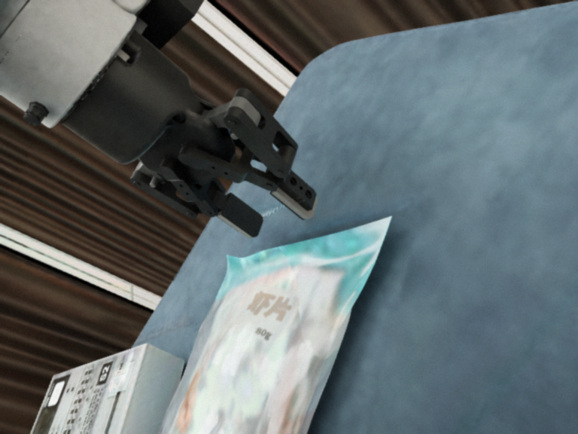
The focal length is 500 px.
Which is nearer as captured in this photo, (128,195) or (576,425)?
(576,425)

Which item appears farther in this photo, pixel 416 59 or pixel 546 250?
pixel 416 59

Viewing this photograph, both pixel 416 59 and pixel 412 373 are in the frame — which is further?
pixel 416 59

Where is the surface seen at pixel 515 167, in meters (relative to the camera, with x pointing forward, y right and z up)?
(0.301, 0.135, 0.029)

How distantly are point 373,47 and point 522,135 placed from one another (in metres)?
0.234

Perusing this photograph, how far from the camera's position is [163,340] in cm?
50.7

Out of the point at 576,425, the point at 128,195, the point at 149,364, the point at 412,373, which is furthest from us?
the point at 128,195

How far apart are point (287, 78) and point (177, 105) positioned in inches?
15.01

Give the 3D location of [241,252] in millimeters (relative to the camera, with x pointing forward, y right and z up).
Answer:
(485, -46, -34)

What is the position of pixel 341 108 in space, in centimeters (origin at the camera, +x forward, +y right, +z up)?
(48.5, 5.1, 10.4)

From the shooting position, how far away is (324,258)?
0.353 meters

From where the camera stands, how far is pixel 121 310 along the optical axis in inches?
36.96

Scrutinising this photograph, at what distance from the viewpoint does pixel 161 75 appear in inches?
11.97

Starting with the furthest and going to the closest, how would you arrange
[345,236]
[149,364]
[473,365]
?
[149,364], [345,236], [473,365]

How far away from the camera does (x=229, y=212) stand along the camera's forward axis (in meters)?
0.399

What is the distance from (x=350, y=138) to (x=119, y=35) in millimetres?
225

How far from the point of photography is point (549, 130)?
0.972 feet

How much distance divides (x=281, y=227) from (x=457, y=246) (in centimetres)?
18.8

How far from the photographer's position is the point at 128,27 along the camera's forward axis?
28.9cm

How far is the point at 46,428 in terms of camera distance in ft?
1.596

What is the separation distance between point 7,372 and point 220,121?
707 millimetres

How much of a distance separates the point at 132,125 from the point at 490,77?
0.247 meters

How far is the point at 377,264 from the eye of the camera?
0.343 m
